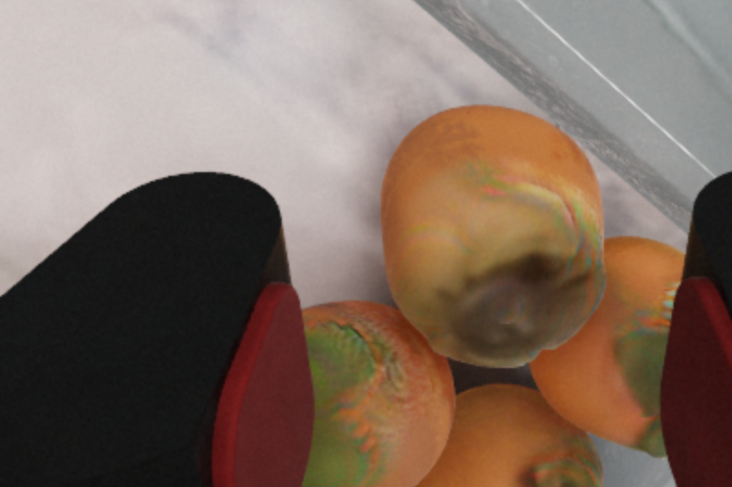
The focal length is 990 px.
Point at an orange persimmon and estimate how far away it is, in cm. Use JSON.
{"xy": [498, 237], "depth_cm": 16.2}
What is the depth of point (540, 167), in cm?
17.1
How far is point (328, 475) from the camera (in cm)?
17.0
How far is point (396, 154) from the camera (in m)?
0.187
